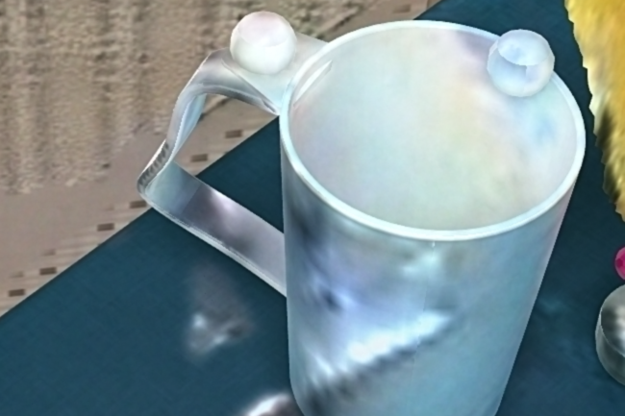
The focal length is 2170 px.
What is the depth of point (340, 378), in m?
0.592
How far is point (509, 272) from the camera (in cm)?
55.3
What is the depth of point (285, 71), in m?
0.572
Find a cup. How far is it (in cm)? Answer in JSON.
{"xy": [428, 158], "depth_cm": 61.5}
